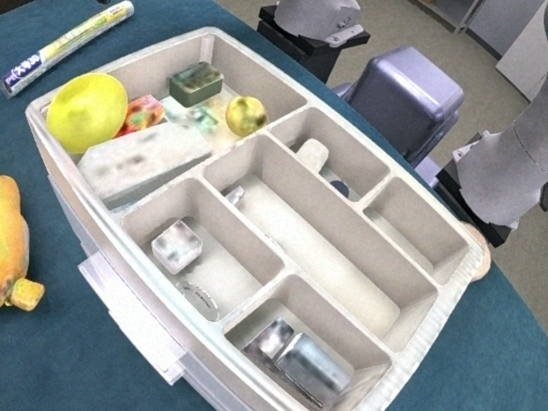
distance from pixel x=41, y=18 to pixel x=222, y=203? (in centimetres)
I get 74.1 centimeters.

What's the camera's distance to pixel x=136, y=247? (in centimetres)
About 11.1 centimeters.

is the small whitish cube at x=167, y=251 nearer to camera compared to the dark green small block at x=200, y=90
yes

What's the straight distance from the dark green small block at x=200, y=90 over to the small whitish cube at x=167, y=251? (in centimetres)
I get 9.9 centimeters.

